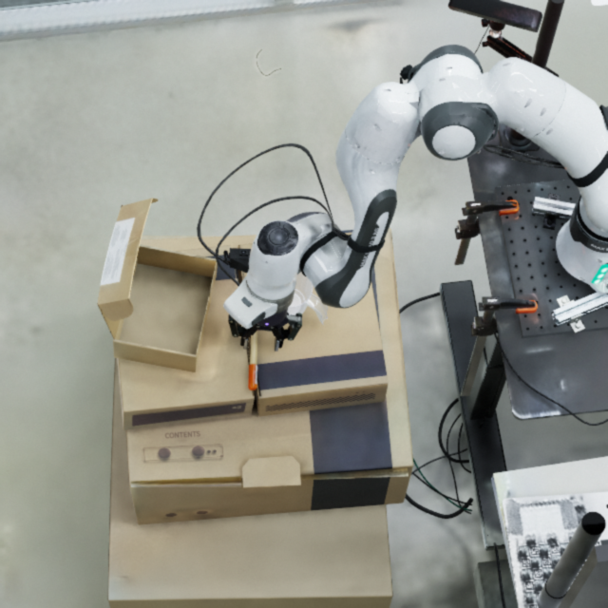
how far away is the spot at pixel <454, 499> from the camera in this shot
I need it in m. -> Measured from the camera, the spot at pixel <454, 499> is 4.0 m away.
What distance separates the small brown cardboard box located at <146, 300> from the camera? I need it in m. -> The photo places the small brown cardboard box located at <146, 300> at a depth of 3.4 m.
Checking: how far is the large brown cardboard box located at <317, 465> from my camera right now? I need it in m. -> The distance from the camera to the large brown cardboard box located at <317, 465> comes out to 3.4 m.
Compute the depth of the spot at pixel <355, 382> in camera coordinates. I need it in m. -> The spot at pixel <355, 382> lies at roughly 3.4 m from the camera.
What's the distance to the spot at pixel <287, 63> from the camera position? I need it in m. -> The depth at the spot at pixel <287, 63> is 4.5 m.
